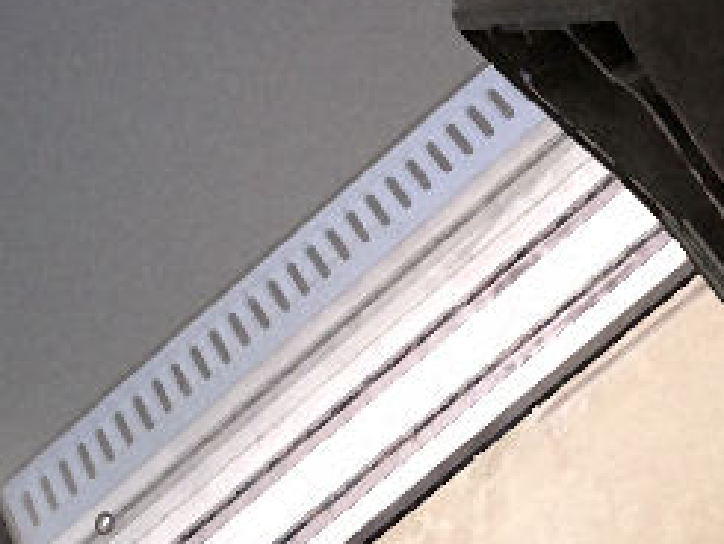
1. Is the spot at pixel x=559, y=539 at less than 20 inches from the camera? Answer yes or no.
Yes
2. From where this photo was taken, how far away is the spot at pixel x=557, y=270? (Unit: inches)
17.7
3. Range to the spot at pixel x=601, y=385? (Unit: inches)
16.7
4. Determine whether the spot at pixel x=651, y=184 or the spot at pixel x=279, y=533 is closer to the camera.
spot at pixel x=651, y=184
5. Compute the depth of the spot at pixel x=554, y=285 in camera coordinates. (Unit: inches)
17.7
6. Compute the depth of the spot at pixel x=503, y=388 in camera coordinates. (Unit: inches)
17.4
